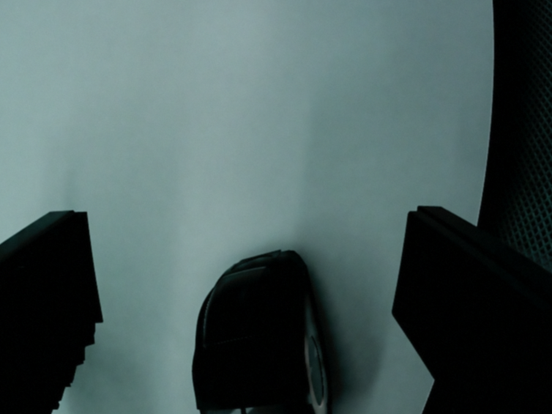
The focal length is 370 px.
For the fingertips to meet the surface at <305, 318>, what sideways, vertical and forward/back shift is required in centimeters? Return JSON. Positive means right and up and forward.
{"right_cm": 2.7, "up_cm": -5.1, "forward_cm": 5.8}

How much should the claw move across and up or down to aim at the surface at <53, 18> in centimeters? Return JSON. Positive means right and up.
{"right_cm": -12.7, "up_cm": 10.7}

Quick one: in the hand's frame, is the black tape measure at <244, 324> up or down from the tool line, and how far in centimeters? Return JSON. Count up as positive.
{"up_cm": -3.8}

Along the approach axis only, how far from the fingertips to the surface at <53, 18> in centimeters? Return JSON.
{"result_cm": 16.8}

